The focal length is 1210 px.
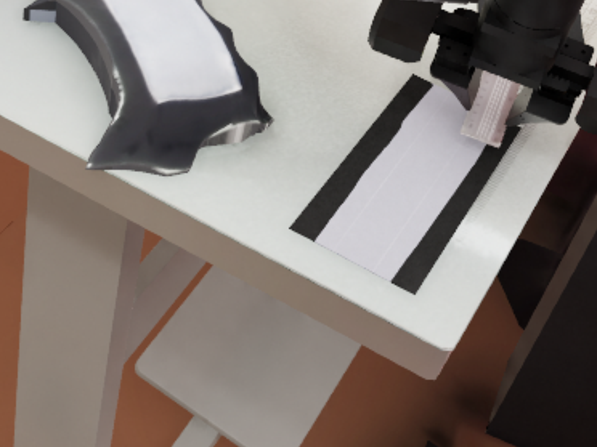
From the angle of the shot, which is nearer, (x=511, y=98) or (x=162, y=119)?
(x=162, y=119)

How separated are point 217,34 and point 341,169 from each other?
0.419 feet

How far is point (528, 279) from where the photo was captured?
1800mm

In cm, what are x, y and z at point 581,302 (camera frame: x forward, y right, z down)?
(142.7, 33.6, 9.3)

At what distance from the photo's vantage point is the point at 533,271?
5.932 ft

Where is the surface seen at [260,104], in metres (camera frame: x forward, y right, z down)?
(0.843, -0.026, -0.083)

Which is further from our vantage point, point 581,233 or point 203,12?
point 581,233

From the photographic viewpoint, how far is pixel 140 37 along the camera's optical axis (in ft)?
2.712

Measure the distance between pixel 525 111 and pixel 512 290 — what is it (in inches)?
40.11

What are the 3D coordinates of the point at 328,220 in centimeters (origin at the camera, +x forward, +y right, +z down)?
(79.8, 2.0, -0.2)

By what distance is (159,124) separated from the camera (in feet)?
2.632

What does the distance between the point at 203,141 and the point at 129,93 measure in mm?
59

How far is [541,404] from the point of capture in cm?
156.6

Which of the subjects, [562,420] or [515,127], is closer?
[515,127]

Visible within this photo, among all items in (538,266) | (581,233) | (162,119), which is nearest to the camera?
(162,119)

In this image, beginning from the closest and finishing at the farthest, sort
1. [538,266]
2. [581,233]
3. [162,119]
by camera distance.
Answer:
[162,119], [581,233], [538,266]

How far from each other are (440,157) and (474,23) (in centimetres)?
10.8

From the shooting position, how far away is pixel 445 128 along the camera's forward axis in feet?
2.911

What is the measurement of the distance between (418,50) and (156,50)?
0.177 metres

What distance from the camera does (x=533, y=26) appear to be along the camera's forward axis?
2.382 feet

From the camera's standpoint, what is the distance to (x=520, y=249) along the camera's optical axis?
1840mm

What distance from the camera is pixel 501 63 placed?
2.533 ft

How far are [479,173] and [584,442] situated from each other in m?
0.831
